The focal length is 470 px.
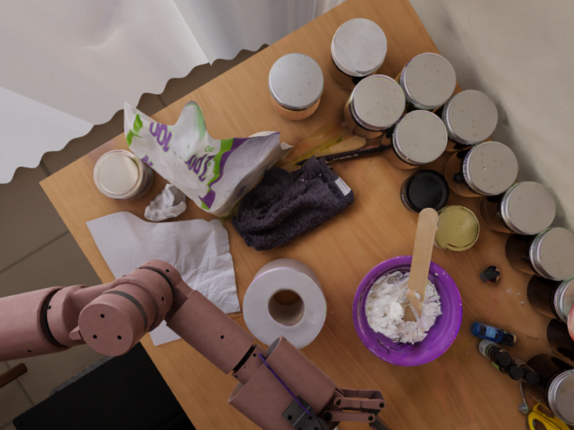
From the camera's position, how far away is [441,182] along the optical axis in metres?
0.684

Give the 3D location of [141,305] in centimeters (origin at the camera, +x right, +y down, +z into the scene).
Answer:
(-13.4, 8.3, 45.1)

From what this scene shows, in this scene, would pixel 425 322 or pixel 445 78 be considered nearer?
pixel 445 78

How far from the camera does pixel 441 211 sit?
679 mm

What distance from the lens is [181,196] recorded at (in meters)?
0.703

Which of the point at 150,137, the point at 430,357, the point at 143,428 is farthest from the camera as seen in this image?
the point at 143,428

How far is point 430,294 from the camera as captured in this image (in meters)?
0.699

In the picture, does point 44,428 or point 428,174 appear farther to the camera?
point 44,428

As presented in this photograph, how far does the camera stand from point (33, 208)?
1.478 metres

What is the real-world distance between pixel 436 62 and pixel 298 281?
0.350m

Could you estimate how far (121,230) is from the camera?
0.724 metres

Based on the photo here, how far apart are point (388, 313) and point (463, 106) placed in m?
0.306

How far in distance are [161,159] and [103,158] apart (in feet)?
0.388

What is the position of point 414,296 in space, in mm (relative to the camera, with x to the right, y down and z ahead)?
(188, 120, 687)

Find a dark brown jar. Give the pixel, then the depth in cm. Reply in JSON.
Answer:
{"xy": [550, 368], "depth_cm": 67.2}

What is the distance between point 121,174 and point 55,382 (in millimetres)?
1087

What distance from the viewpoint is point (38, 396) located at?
1.490 m

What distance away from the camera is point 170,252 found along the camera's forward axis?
2.298 ft
